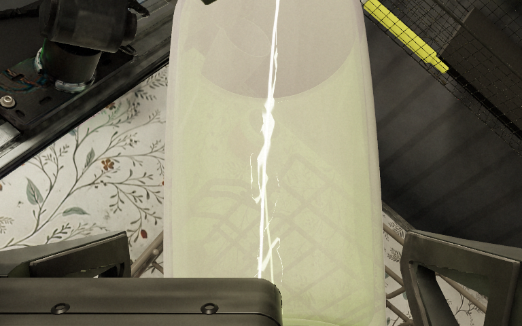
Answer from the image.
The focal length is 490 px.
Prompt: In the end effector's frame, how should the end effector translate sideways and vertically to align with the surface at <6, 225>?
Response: left by 257 millimetres; down by 134 millimetres

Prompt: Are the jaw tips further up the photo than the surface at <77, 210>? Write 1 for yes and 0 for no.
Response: 0

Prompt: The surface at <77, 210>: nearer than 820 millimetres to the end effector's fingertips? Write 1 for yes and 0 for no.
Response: 1

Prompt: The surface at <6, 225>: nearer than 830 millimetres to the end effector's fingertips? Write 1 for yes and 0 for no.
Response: 1

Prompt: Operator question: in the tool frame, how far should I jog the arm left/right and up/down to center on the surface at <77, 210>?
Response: left by 203 millimetres; down by 140 millimetres

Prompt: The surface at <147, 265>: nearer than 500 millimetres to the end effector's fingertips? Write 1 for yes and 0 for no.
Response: 1

